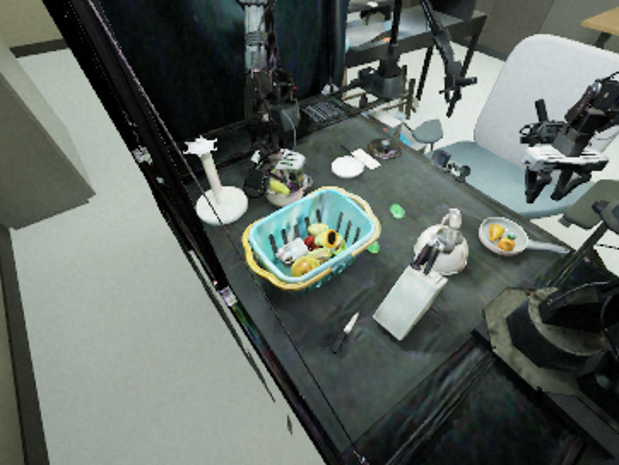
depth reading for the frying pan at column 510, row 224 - 74.8 cm
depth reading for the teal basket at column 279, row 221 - 67.1 cm
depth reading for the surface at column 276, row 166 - 76.7 cm
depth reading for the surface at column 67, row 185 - 186.4 cm
